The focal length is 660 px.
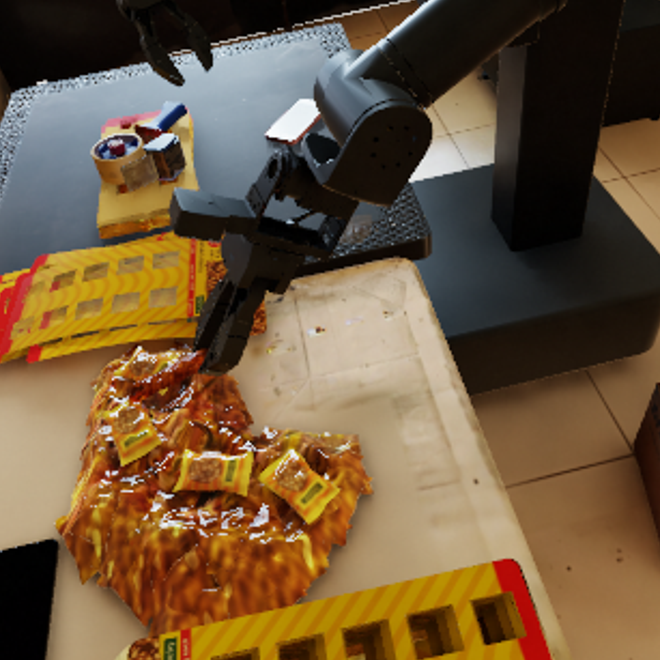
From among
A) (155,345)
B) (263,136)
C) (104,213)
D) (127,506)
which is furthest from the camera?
(263,136)

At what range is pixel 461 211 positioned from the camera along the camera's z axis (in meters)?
1.672

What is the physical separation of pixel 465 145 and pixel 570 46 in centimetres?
119.1

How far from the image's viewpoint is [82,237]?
1104 mm

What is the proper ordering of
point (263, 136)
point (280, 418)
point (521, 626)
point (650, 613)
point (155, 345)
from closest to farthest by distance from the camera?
point (521, 626)
point (280, 418)
point (155, 345)
point (263, 136)
point (650, 613)

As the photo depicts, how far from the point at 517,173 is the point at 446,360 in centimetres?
69.1

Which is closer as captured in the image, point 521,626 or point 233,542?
point 521,626

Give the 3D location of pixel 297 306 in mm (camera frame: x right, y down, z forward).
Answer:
(-48, -40, 960)

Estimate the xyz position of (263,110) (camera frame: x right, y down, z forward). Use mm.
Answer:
(-136, -449, 1293)

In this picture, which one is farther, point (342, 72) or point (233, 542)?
point (233, 542)

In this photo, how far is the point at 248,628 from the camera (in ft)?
1.879

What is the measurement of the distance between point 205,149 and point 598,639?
47.43 inches

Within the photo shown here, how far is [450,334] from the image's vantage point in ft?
4.665

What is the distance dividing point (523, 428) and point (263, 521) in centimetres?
104.6

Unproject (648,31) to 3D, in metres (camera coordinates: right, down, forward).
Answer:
(1.017, -0.966, 2.018)

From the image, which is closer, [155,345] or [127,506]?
[127,506]

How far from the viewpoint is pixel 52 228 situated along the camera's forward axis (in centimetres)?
113.0

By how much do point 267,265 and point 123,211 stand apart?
1.714ft

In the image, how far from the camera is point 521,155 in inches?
52.96

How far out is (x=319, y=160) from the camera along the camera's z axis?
589mm

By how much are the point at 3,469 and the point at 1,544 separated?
0.102 m

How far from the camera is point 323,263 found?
99.4cm

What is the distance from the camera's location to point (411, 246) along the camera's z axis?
0.998 metres
